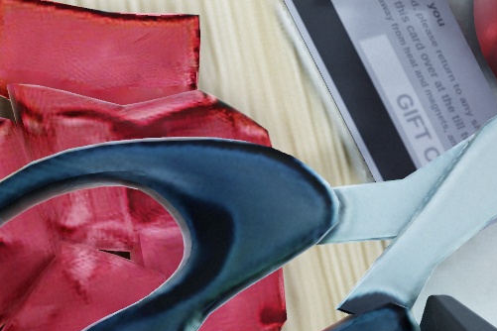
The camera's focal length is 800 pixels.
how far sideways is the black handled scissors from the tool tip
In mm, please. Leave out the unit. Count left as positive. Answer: -9
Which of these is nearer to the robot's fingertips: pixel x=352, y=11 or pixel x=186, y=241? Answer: pixel x=186, y=241
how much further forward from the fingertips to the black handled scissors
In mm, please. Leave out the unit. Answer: 8
